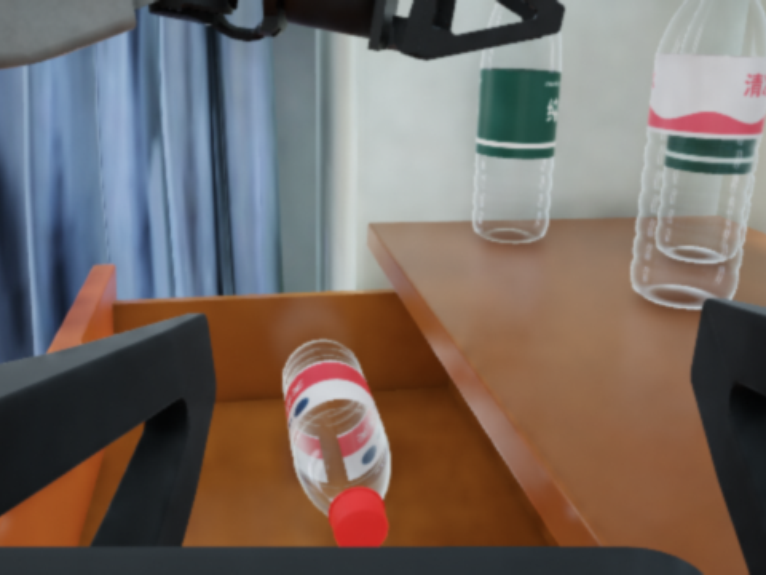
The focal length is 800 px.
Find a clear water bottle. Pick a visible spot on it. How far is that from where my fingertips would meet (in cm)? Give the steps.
Where the fingertips would meet: pixel (452, 345), depth ~ 12.1 cm
Clear water bottle: pixel (706, 104), depth ~ 45.0 cm
Forward = object depth - fingertip depth = 45.0 - 12.1 = 32.9 cm
Right of the fingertips ~ 15.6 cm
Down from the fingertips ~ -11.2 cm
Distance = sqrt(forward**2 + right**2 + down**2) = sqrt(32.9**2 + 15.6**2 + (-11.2)**2) = 38.1 cm
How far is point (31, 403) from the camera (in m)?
0.069
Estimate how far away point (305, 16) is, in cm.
46.1
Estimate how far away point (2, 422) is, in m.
0.065
